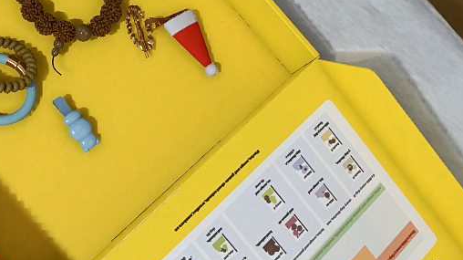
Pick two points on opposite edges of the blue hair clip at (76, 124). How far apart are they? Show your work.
True size ≈ 5.5 cm
Edges: (55, 99), (94, 146)
Apparent size = √((94 − 55)² + (146 − 99)²) = 61 px
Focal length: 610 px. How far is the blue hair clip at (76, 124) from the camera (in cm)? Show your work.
Depth = focal length × true size / apparent size = 610 × 5.5 / 61 = 55.0 cm
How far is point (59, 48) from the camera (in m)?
0.556
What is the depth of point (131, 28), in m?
0.590
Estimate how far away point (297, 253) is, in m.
0.545
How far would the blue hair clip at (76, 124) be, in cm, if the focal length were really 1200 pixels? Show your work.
Depth = focal length × true size / apparent size = 1200 × 5.5 / 61 = 108.2 cm
